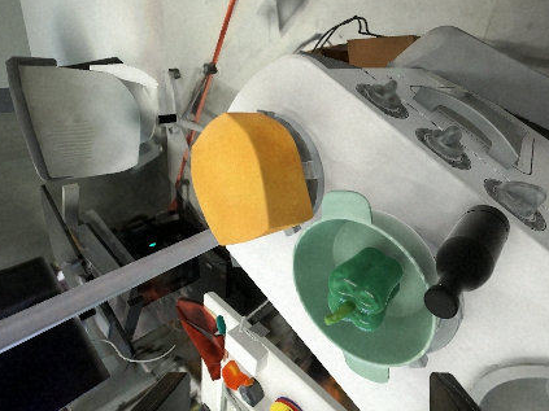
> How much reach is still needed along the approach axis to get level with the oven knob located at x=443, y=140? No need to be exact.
Approximately 17 cm.
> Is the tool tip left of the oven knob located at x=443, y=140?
Yes.
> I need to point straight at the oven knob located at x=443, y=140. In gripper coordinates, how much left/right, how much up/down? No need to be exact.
Right by 11 cm, up by 12 cm.
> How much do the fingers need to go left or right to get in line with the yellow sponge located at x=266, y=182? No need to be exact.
Left by 4 cm.
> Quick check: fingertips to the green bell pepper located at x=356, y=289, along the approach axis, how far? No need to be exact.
Approximately 11 cm.
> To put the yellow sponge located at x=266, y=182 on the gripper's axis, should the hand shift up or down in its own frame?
Up.
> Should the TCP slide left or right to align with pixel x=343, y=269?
Right.
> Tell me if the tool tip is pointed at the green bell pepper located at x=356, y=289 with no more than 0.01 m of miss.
No.
